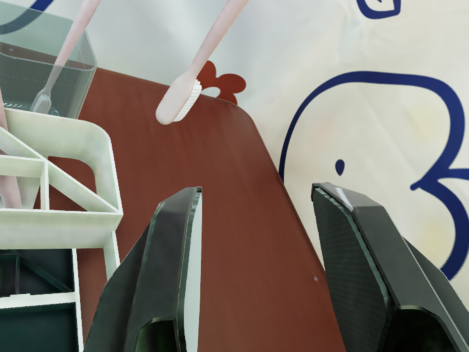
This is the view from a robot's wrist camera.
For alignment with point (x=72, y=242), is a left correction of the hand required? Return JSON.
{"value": true}
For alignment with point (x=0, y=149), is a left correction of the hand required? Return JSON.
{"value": true}
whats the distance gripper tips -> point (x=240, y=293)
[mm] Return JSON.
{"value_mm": 257}
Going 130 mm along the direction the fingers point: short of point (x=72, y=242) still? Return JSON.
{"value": false}
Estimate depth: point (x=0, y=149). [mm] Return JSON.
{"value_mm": 215}
